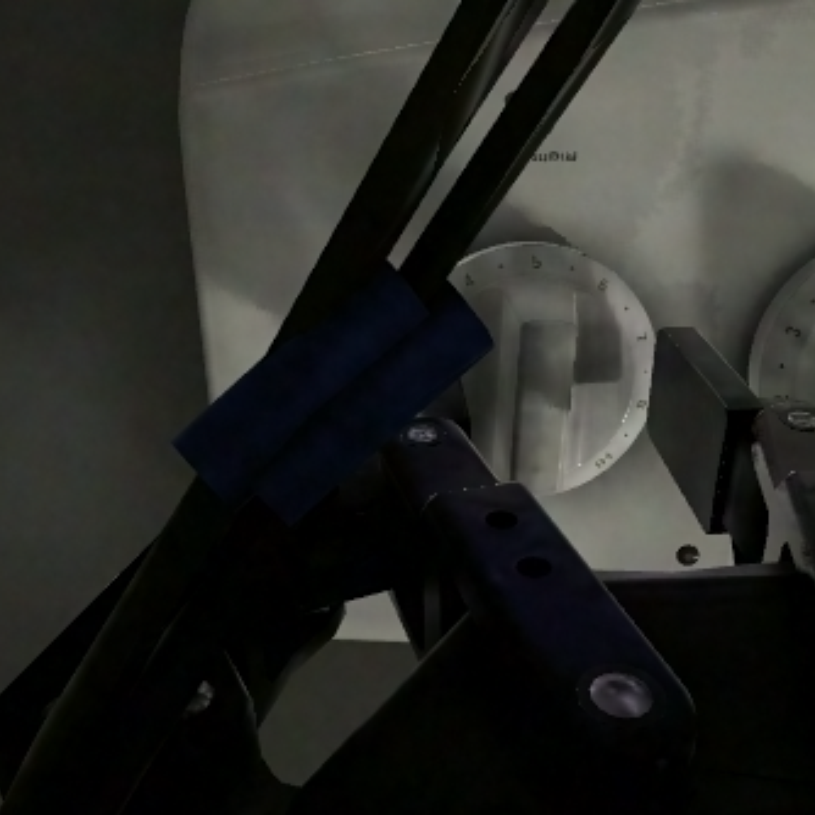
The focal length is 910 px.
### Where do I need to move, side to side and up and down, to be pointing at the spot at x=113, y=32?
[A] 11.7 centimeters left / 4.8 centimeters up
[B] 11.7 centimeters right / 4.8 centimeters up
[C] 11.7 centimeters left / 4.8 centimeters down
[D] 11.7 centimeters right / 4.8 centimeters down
A

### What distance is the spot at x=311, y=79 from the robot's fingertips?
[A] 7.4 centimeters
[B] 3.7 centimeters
A

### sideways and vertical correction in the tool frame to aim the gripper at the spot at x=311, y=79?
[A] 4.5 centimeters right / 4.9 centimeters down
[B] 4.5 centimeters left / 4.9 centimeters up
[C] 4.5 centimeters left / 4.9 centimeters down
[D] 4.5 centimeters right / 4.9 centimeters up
B

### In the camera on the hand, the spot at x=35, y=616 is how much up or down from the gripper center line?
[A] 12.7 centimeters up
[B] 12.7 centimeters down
B

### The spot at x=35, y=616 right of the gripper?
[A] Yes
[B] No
B

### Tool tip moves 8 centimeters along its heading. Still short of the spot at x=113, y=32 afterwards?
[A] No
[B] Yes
B

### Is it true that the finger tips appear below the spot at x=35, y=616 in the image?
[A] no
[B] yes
A

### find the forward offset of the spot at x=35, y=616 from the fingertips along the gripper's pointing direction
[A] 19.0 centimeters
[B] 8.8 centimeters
B

